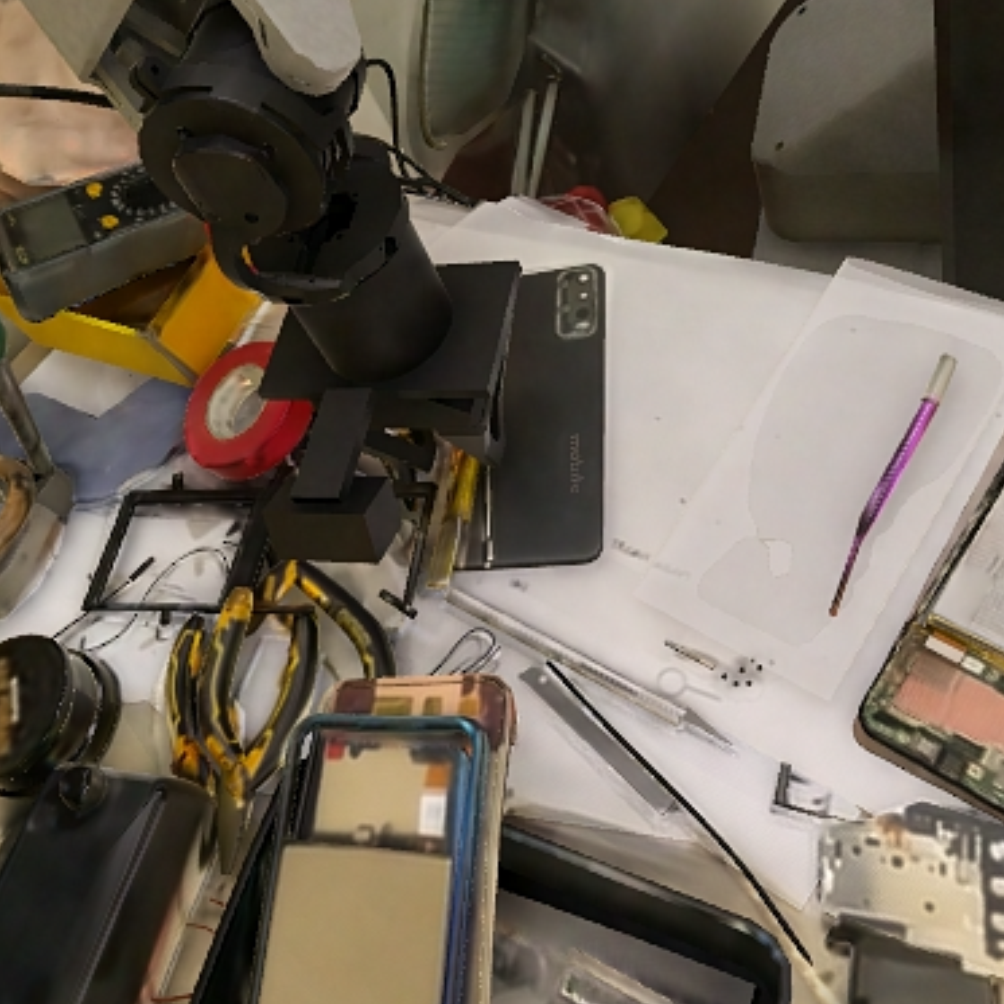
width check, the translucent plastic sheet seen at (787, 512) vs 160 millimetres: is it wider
no
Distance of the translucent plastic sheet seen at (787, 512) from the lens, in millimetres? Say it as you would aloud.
four hundred eighty-five millimetres
